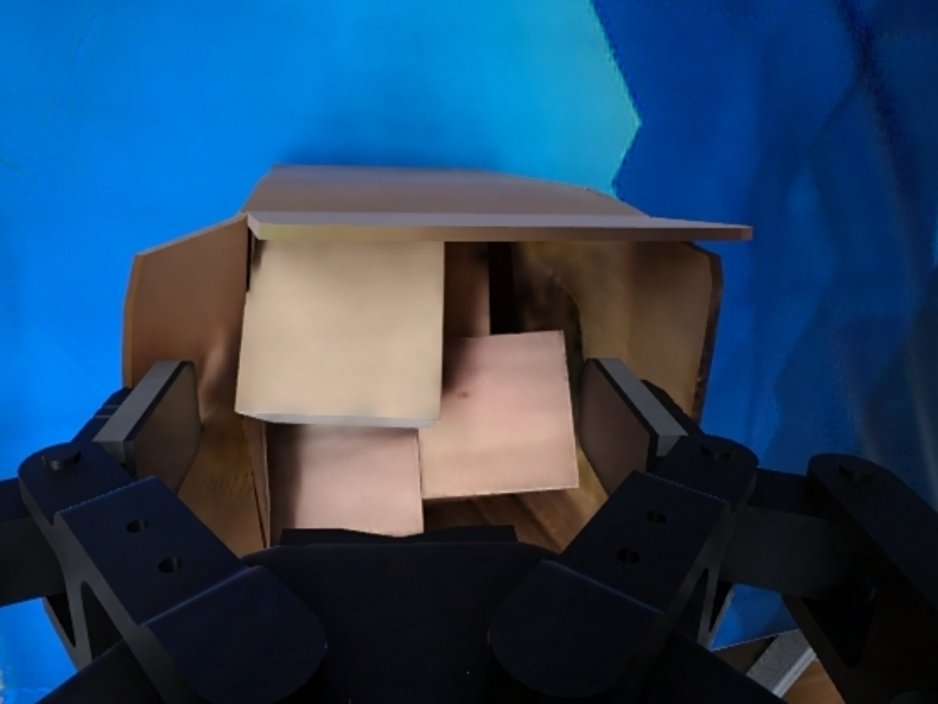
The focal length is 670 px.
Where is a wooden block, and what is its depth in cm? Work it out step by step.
Pixel: (517, 429)
Edges: (489, 336), (500, 492)
Apparent size = sqrt((500 - 489)^2 + (492 - 336)^2) = 156 px
Physical size ≈ 4.8 cm
Depth = focal length * physical size / apparent size = 670 * 4.8 / 156 = 20.6 cm
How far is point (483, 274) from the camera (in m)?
0.214
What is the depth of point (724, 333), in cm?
38.0
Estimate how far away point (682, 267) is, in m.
0.170
